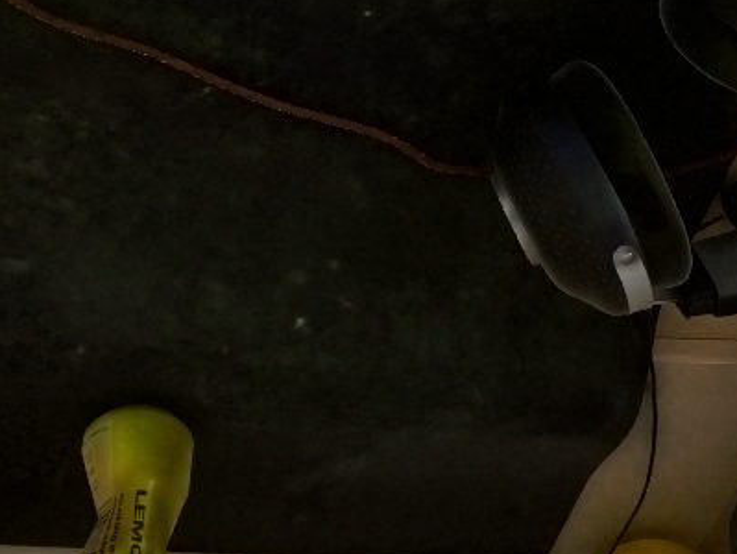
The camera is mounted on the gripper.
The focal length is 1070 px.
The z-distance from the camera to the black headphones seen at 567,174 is 40.6 centimeters.
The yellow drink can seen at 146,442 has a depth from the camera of 58.2 centimeters.
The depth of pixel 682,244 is 41.8 centimeters.
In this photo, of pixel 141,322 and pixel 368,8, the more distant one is pixel 141,322.
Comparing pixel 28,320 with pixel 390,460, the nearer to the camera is pixel 28,320.
